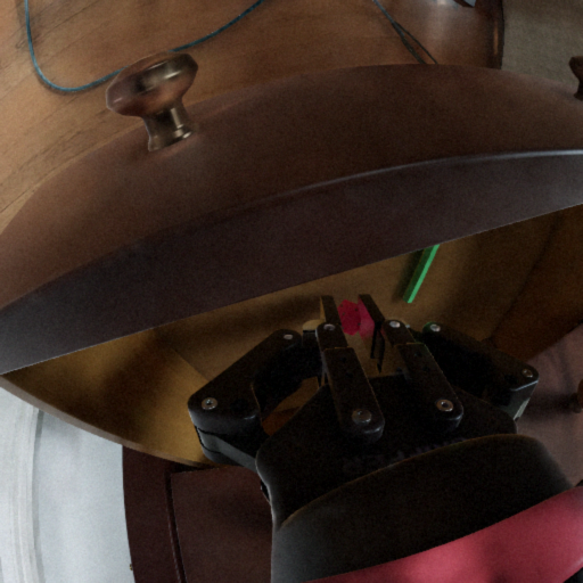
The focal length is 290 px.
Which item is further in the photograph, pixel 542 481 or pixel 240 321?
pixel 240 321

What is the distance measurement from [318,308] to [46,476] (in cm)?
144.6

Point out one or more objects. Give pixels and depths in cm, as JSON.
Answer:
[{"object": "green writing utensil", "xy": [425, 260], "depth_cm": 16.4}]

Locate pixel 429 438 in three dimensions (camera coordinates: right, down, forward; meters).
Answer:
(0.039, 0.041, 0.067)

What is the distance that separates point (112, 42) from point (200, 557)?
654mm

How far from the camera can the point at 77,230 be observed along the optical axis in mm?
44

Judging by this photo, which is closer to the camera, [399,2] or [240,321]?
[240,321]

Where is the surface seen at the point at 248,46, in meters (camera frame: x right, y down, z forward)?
(-0.073, -0.420, 0.363)

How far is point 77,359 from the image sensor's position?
9.3cm

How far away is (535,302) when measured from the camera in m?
0.226

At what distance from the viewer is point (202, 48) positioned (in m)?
0.348

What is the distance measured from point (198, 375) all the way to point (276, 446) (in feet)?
0.543

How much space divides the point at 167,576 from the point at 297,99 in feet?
0.798

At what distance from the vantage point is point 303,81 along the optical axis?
8.5 cm

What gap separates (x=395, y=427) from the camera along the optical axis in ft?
0.240

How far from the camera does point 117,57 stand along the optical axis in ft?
1.021

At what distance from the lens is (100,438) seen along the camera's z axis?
1.223m

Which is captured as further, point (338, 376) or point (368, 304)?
point (368, 304)
